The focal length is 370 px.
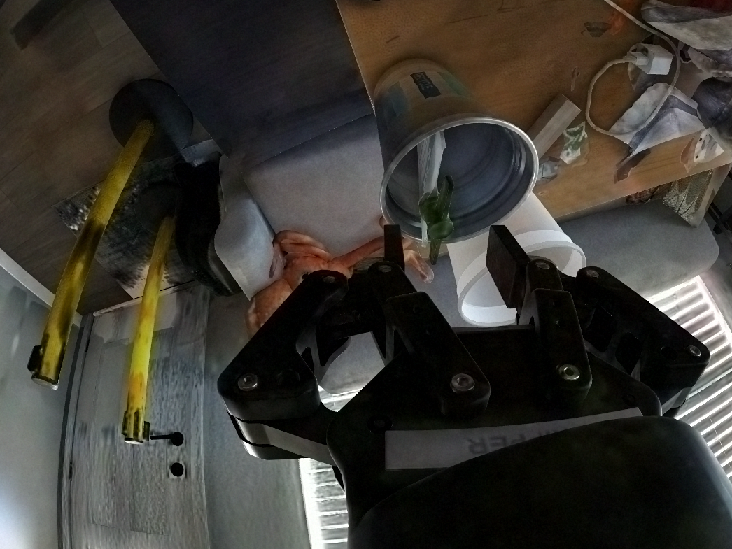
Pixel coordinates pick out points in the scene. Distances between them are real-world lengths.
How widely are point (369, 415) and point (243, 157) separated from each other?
3.078 ft

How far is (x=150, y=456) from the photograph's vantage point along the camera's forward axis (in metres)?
1.377

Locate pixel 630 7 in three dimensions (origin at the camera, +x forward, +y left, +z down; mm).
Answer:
(207, -232, -237)

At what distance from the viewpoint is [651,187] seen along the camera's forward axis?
1.339 feet

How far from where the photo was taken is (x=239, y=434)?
8.9 cm

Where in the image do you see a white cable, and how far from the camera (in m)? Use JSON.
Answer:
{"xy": [631, 59], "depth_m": 0.233}

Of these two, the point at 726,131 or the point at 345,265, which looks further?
the point at 345,265

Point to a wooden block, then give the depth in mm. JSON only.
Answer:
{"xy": [554, 121], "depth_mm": 295}

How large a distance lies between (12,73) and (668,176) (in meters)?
1.871

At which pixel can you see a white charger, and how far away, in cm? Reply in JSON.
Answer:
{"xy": [658, 53], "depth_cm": 22.2}

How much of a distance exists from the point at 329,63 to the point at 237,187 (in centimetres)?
50.2

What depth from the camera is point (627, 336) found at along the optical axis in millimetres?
102

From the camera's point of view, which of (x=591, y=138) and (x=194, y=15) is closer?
(x=591, y=138)

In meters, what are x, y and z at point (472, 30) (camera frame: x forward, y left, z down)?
(0.235, -0.080, -0.189)

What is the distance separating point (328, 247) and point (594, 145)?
961mm

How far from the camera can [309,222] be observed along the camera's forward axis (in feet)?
3.673

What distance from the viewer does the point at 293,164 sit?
0.948 metres

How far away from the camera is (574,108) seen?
28.4 centimetres

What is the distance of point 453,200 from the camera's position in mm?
258

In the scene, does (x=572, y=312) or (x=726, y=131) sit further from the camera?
(x=726, y=131)
